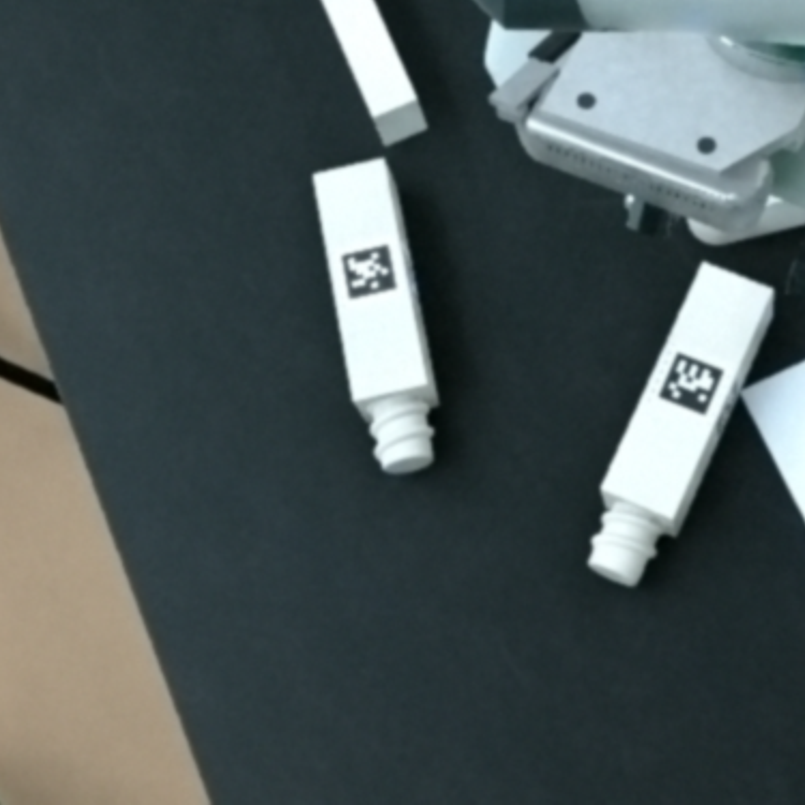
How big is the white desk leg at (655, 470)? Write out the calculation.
True span ~ 12.8 cm
Opposite edges: (609, 579), (740, 277)
Span in the image = sqrt((740 - 609)**2 + (579 - 277)**2) = 329 px
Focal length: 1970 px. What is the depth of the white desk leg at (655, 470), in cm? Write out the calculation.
Distance from the camera = focal length * true span / span in the image = 1970 * 12.8 / 329 = 76.6 cm
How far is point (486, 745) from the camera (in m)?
0.744
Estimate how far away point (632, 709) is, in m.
0.744
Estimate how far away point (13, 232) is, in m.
0.846
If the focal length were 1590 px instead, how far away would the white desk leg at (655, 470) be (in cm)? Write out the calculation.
Distance from the camera = focal length * true span / span in the image = 1590 * 12.8 / 329 = 61.9 cm
